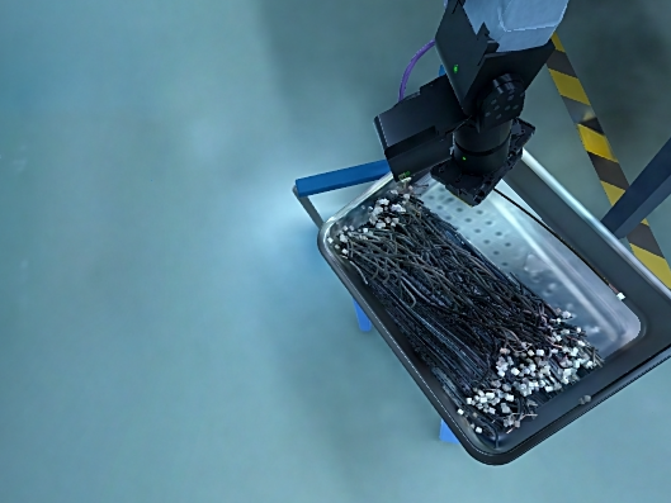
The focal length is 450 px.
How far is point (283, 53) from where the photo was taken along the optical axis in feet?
4.554

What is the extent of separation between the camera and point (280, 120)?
51.72 inches

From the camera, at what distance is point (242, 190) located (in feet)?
4.161

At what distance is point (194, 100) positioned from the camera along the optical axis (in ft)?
4.639

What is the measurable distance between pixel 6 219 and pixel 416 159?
1.534 meters

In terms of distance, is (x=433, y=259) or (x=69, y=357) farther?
(x=69, y=357)

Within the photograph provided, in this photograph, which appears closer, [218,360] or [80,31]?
[218,360]

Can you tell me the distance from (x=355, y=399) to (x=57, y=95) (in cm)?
143.9

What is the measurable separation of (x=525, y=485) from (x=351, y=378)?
42.3 centimetres

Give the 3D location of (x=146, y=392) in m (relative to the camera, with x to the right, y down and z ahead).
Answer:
(-0.513, 0.385, 1.132)

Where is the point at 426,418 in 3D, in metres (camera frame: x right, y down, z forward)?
(0.199, 0.379, 0.959)

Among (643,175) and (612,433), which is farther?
(612,433)

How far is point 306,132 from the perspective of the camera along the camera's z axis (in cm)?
128.1

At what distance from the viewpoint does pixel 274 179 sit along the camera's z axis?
1.256m

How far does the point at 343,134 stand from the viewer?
1.251 m

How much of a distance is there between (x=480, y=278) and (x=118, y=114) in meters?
1.338

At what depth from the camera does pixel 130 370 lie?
1164 millimetres
